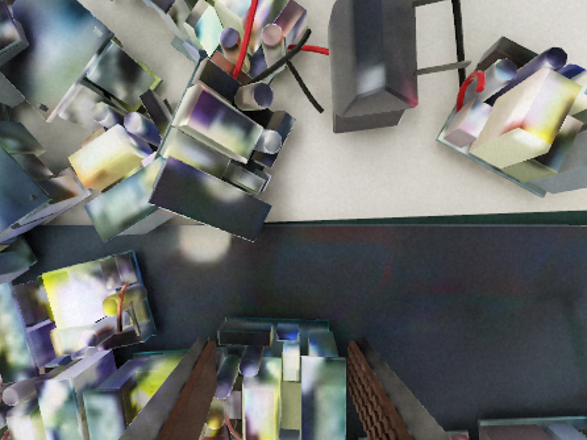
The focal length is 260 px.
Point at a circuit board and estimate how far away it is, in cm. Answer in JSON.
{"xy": [65, 88], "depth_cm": 10.7}
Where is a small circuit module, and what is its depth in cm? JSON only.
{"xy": [516, 124], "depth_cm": 9.0}
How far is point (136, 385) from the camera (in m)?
0.124
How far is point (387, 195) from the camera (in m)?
0.129
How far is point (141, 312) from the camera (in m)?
0.135
